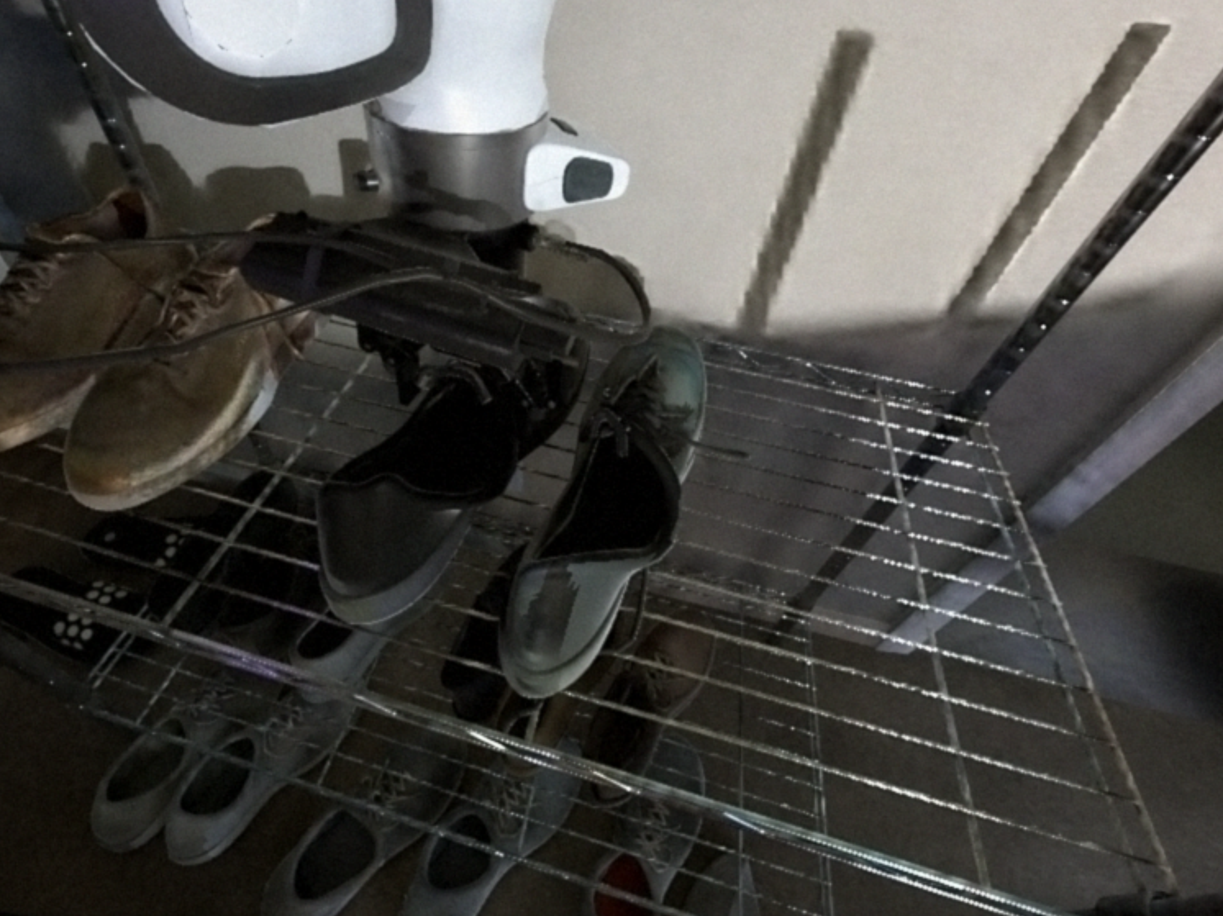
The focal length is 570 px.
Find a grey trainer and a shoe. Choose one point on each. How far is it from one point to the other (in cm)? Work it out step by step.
Grey trainer: pixel (351, 839), depth ~ 71.2 cm
Shoe: pixel (546, 643), depth ~ 29.7 cm
Gap in the image plane ~ 49.7 cm
Depth gap = 71.2 - 29.7 = 41.5 cm
Distance = sqrt(gap in the image plane**2 + depth gap**2) = sqrt(49.7**2 + 41.5**2) = 64.7 cm
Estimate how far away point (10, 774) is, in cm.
75.8
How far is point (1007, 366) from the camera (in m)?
0.50
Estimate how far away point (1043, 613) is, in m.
1.03
